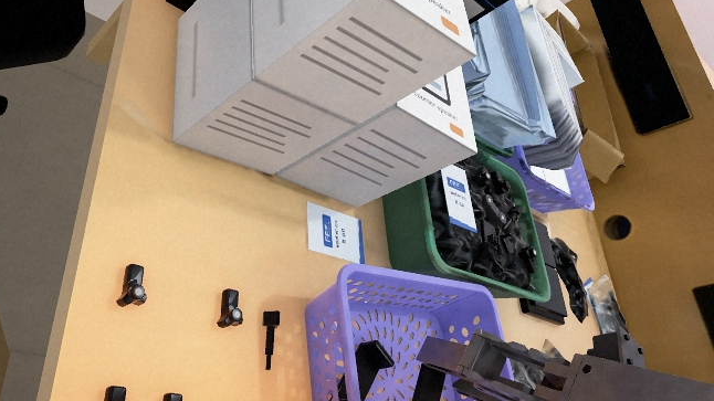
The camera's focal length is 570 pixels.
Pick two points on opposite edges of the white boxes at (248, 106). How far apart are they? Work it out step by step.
Physical size ≈ 16.9 cm
Edges: (189, 8), (284, 166)
Size in pixels = √((284 − 189)² + (166 − 8)²) = 184 px
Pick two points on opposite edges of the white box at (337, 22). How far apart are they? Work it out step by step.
Physical size ≈ 15.4 cm
Edges: (252, 25), (467, 19)
Size in pixels = √((467 − 252)² + (25 − 19)²) = 215 px
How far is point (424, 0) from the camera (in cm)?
37.2
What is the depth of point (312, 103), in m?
0.437
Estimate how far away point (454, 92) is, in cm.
52.7
